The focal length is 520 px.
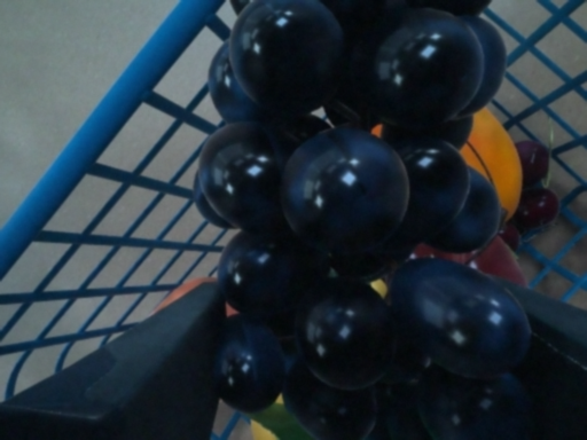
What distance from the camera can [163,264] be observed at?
0.346 m

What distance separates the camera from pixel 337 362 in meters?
0.075

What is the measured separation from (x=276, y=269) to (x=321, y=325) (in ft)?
0.045

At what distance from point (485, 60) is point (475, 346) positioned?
46 millimetres

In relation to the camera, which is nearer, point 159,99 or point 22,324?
point 159,99

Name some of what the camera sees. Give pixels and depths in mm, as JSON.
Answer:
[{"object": "cherry", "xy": [540, 211], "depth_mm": 293}, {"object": "blue plastic basket", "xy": [170, 36], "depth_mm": 155}, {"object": "black grapes", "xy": [476, 335], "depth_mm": 74}]

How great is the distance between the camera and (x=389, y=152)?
0.062 meters

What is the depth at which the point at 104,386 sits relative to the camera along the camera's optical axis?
0.060 m

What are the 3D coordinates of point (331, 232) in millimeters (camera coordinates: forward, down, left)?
(60, 1, -4)

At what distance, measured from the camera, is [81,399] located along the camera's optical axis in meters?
0.057

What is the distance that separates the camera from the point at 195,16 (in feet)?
0.506

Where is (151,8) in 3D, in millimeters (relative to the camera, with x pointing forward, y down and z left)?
(330, -135, 91)

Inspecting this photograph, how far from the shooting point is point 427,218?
0.079 metres

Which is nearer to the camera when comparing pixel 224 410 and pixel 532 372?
pixel 532 372

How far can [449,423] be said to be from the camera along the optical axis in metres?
0.081

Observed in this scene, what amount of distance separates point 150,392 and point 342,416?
36mm

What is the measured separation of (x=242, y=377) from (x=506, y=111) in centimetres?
26.3

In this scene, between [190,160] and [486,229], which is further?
[190,160]
